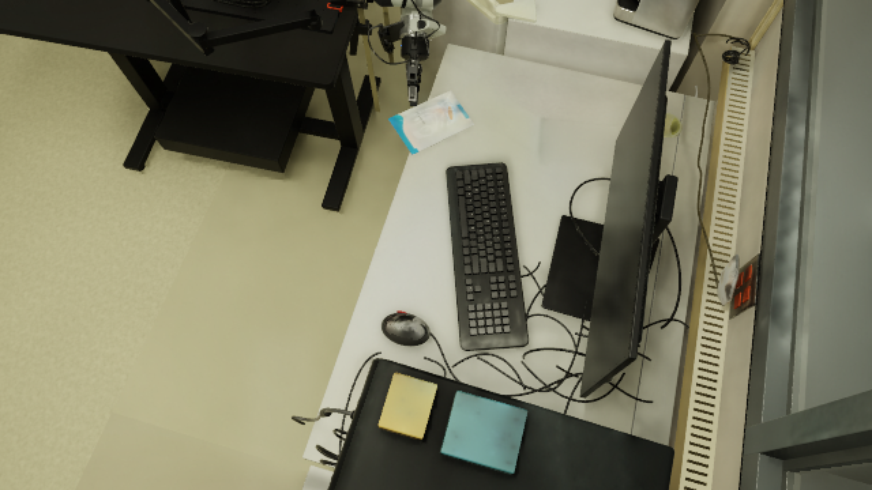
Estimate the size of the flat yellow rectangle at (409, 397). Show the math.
Real span ≈ 8.0 cm
Edge pixels: (399, 434), (416, 378)
Span in pixels = √((416 - 399)² + (434 - 378)²) = 59 px
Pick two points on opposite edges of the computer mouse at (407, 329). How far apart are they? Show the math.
Real span ≈ 11.5 cm
Edge pixels: (381, 321), (429, 337)
Span in pixels = √((429 - 381)² + (337 - 321)²) = 51 px
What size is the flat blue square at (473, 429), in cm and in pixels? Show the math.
Real span ≈ 10.3 cm
Edge pixels: (448, 422), (520, 442)
Span in pixels = √((520 - 448)² + (442 - 422)²) = 75 px
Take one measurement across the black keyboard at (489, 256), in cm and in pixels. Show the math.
Real span ≈ 15.6 cm
Edge pixels: (452, 259), (517, 254)
Span in pixels = √((517 - 452)² + (259 - 254)²) = 65 px
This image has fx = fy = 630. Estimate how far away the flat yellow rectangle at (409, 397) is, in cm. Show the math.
Distance from the camera = focal length · real span / span in pixels = 630 · 8.0 / 59 = 85.4 cm
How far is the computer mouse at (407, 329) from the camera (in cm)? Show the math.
Distance from the camera = focal length · real span / span in pixels = 630 · 11.5 / 51 = 142.1 cm
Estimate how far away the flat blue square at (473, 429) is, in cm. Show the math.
Distance from the camera = focal length · real span / span in pixels = 630 · 10.3 / 75 = 86.5 cm
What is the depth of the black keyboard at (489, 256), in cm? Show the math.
Distance from the camera = focal length · real span / span in pixels = 630 · 15.6 / 65 = 151.2 cm
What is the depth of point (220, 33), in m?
1.20
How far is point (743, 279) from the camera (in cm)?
128.0
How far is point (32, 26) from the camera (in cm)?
168.9
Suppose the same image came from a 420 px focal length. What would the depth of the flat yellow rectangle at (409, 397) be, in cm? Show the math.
Distance from the camera = focal length · real span / span in pixels = 420 · 8.0 / 59 = 56.9 cm
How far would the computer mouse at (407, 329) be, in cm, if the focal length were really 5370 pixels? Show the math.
Distance from the camera = focal length · real span / span in pixels = 5370 · 11.5 / 51 = 1210.9 cm
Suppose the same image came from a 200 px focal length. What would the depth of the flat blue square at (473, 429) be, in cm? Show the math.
Distance from the camera = focal length · real span / span in pixels = 200 · 10.3 / 75 = 27.5 cm
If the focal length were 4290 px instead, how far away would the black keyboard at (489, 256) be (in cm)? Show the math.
Distance from the camera = focal length · real span / span in pixels = 4290 · 15.6 / 65 = 1029.6 cm
